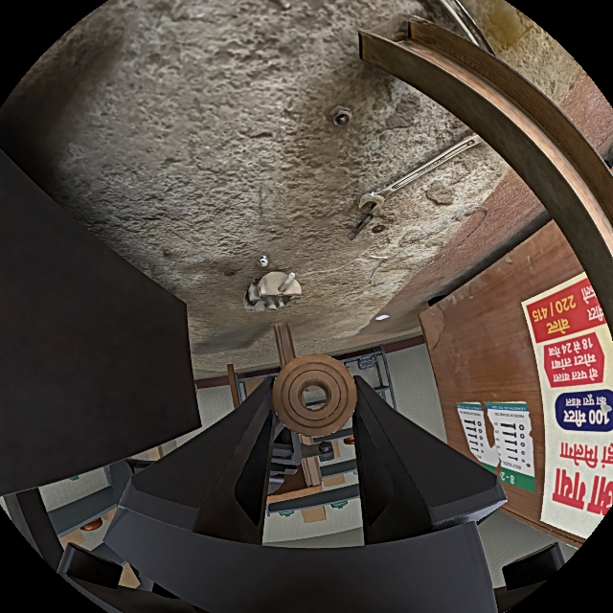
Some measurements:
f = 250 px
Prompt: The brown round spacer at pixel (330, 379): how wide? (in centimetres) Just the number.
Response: 3.3

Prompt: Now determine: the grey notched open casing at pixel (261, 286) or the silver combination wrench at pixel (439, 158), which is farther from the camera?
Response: grey notched open casing

